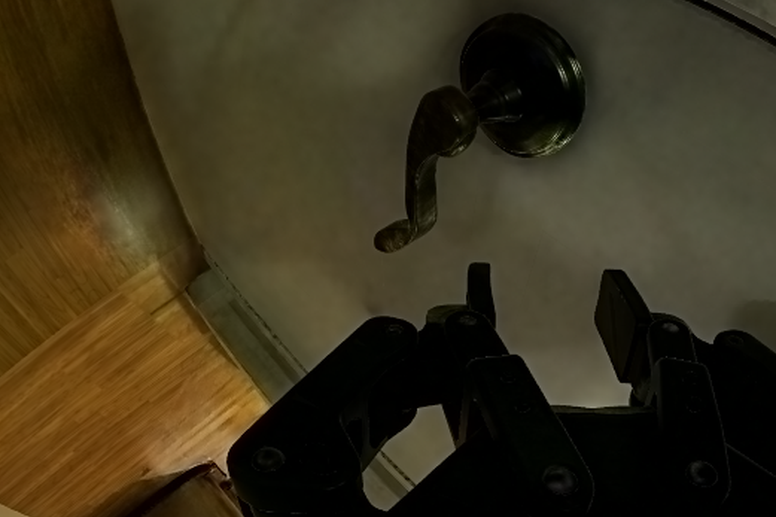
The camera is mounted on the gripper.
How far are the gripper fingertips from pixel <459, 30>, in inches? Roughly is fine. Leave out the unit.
5
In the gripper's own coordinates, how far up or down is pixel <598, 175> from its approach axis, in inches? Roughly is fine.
1 up
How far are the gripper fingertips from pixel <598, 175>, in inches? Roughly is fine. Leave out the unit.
3
